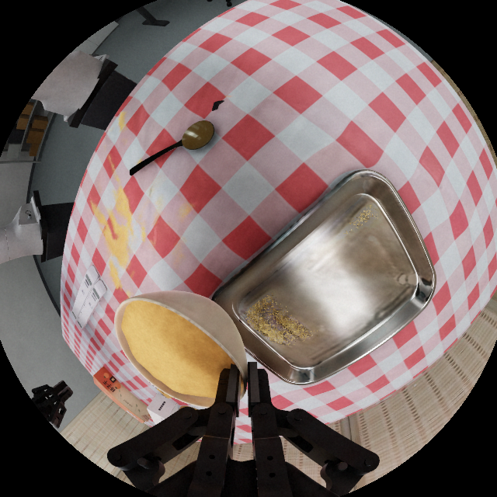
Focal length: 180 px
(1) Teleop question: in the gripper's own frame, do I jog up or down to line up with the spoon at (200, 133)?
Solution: up
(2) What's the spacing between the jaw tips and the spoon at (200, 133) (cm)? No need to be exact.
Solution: 24
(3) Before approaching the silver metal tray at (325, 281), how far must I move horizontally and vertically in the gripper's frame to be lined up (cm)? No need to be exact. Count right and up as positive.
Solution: [+9, +4]
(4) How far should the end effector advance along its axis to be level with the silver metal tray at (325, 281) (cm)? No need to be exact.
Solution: 9
